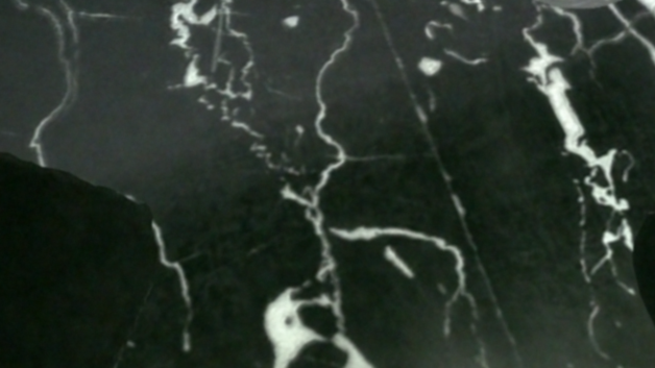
Looking at this photo, what's the depth of the point at (199, 235)? Answer in centimeters.
=> 21.0
Is it more than 10 centimetres from the camera to the point at (581, 231)? (Y/N)
=> Y
Let me know the depth of the point at (498, 72). Answer in centimeters.
=> 21.7
Work out how far the point at (581, 231) is from the point at (377, 34). Answer in centimeters.
=> 9.1
What's the depth of the point at (553, 136) in this frame? Answer in centimeters.
=> 20.7
the camera and the point at (322, 2) more than 17 centimetres apart? (Y/N)
=> Y
Estimate how far from the lens the point at (377, 34) is. Answer in centimeters.
=> 22.7
distance camera the point at (202, 41)
Answer in centimeters.
=> 23.4
